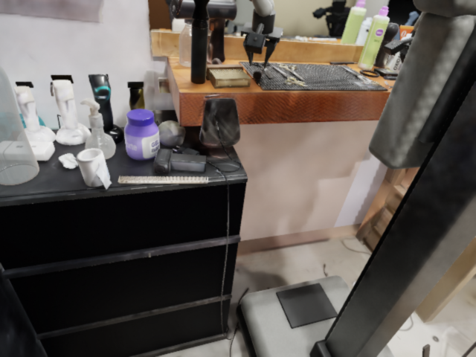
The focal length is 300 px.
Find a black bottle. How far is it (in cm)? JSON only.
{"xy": [196, 59], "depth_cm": 77.0}
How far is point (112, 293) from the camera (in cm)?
90.6
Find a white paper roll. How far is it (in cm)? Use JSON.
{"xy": [87, 163], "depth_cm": 66.1}
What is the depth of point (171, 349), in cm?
115.9
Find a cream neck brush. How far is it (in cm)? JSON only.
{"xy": [219, 79], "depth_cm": 78.5}
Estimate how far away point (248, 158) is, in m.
1.34
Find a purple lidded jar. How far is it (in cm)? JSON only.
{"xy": [135, 140], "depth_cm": 76.2}
